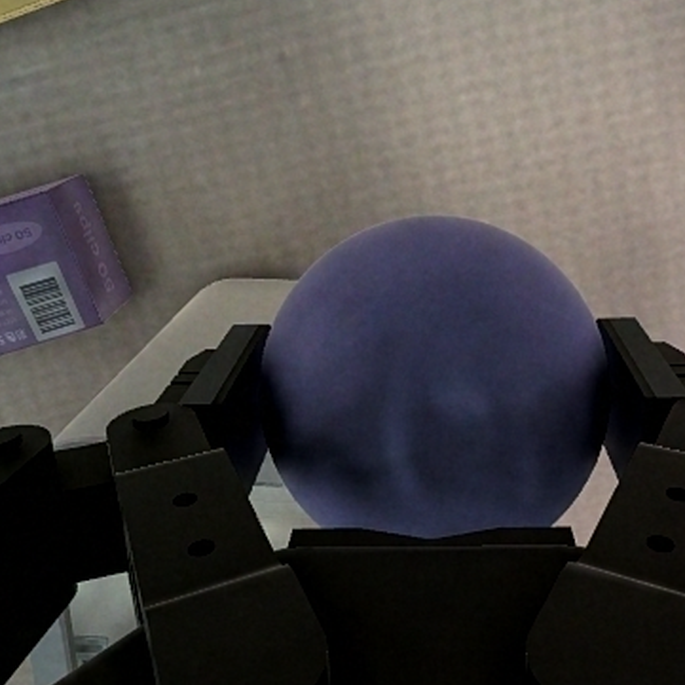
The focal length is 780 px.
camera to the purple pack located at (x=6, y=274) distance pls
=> 34.7 cm
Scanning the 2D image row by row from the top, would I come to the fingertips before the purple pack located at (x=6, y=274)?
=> no
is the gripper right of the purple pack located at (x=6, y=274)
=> yes
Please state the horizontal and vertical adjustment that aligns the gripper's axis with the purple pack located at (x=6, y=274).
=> left 18.9 cm, down 3.9 cm
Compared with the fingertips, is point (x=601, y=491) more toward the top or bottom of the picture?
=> bottom
